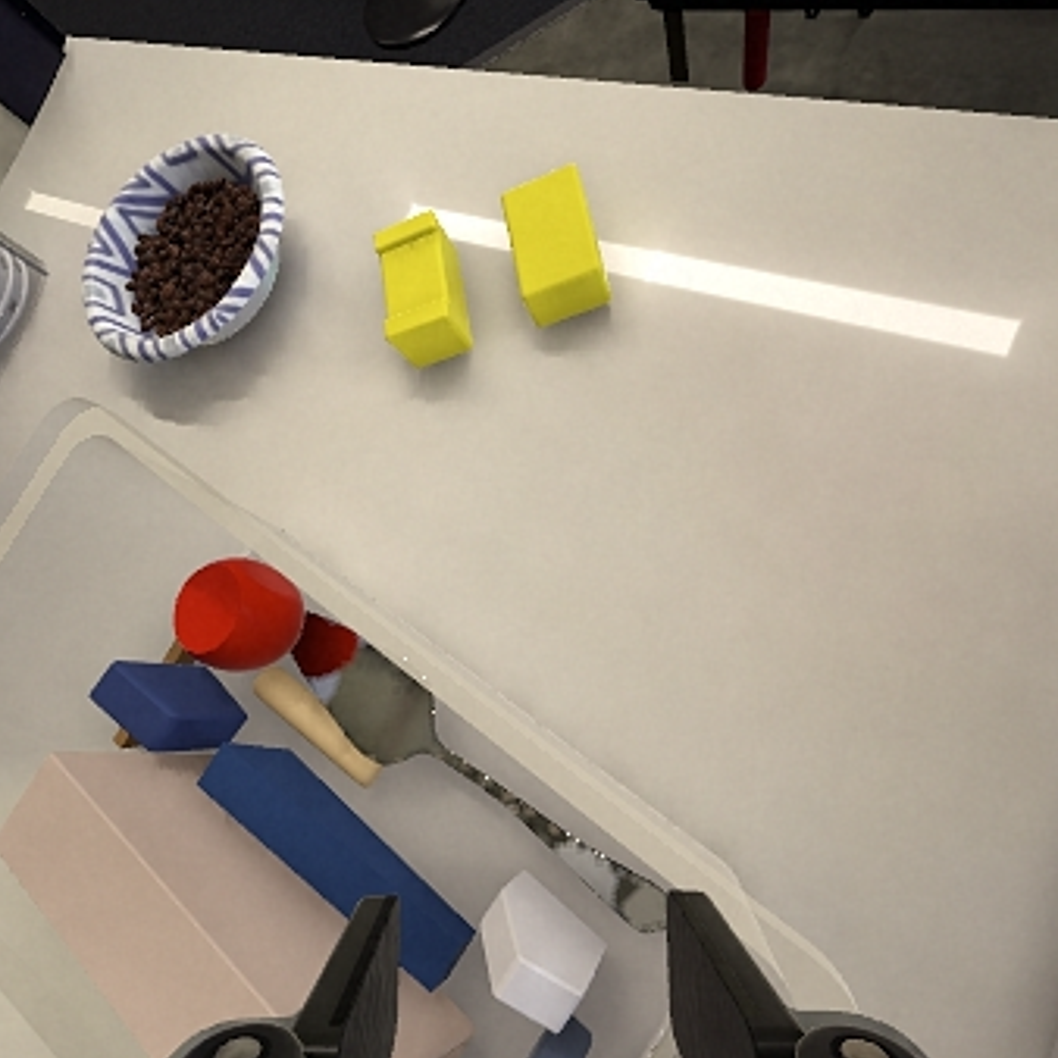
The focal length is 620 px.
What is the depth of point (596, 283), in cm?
29.2
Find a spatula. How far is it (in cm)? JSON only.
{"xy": [370, 708], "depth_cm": 28.7}
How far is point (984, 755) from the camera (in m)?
0.221
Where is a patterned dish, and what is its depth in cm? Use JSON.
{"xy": [186, 170], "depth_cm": 39.5}
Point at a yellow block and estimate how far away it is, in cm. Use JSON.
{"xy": [552, 289], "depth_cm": 29.2}
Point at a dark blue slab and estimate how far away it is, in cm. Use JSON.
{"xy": [273, 780], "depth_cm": 27.7}
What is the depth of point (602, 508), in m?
0.287
